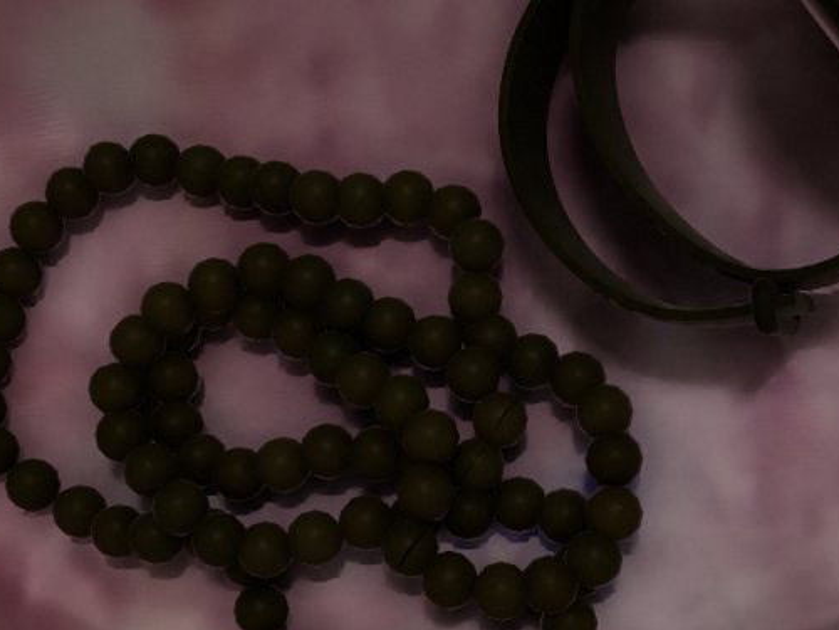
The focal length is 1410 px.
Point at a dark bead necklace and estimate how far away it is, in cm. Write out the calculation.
Pixel: (608, 464)
Edge pixels: (45, 196), (597, 617)
Size in the image = sqrt((597 - 45)^2 + (617 - 196)^2) = 694 px
Physical size ≈ 11.2 cm
Depth = focal length * physical size / size in the image = 1410 * 11.2 / 694 = 22.8 cm
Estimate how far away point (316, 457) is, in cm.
21.5
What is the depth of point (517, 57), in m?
0.21
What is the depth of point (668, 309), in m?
0.20
